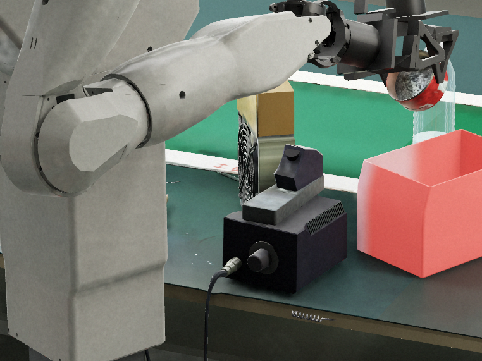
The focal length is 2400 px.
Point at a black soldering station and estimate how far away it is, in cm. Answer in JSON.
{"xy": [294, 266], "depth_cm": 329.5}
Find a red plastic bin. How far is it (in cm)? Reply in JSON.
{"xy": [419, 216], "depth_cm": 334.5}
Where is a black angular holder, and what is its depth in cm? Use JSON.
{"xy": [295, 169], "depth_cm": 335.7}
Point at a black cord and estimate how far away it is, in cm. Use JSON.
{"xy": [213, 280], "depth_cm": 329.6}
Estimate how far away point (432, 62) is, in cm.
314.1
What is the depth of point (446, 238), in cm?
338.2
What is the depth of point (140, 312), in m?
3.235
